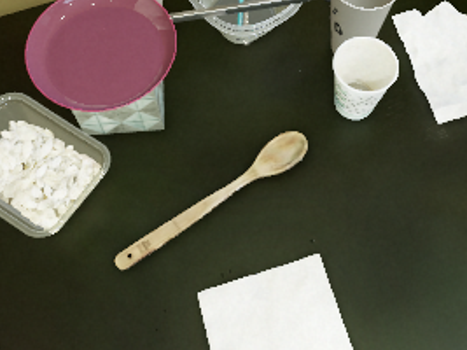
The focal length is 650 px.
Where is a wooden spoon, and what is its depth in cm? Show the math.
Position in the image: (284, 154)
Edge pixels: (115, 264), (304, 138)
Size in the image = √((304 - 115)² + (264 - 138)²) = 227 px
True size ≈ 30.1 cm
Distance from the camera = focal length × true size / size in the image = 650 × 30.1 / 227 = 86.2 cm
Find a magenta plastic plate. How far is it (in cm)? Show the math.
Position in the image: (88, 49)
Edge pixels: (24, 49), (176, 49)
Size in the image = 176 - 24 = 152 px
True size ≈ 18.6 cm
Distance from the camera = focal length × true size / size in the image = 650 × 18.6 / 152 = 79.5 cm
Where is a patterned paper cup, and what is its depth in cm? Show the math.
Position in the image: (361, 72)
Edge pixels: (365, 37), (365, 117)
Size in the image = 117 - 37 = 80 px
True size ≈ 12.0 cm
Distance from the camera = focal length × true size / size in the image = 650 × 12.0 / 80 = 97.5 cm
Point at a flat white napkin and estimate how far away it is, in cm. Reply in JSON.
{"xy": [256, 342], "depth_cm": 80.5}
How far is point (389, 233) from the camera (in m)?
0.889
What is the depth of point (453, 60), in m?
1.020
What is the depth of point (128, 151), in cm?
91.8
